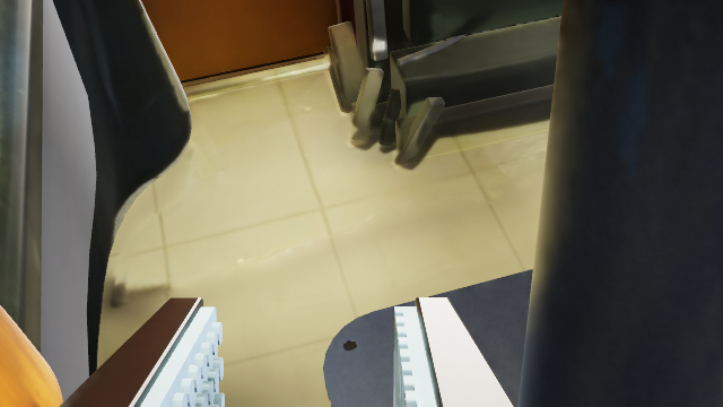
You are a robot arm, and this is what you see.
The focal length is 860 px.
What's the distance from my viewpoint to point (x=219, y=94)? 158.5cm
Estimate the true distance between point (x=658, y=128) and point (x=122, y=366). 31.0cm
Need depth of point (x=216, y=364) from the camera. 11.9cm
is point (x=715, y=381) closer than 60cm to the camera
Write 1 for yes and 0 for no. 1
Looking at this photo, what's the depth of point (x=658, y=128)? 36.2cm
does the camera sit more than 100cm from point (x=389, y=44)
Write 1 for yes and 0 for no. 1
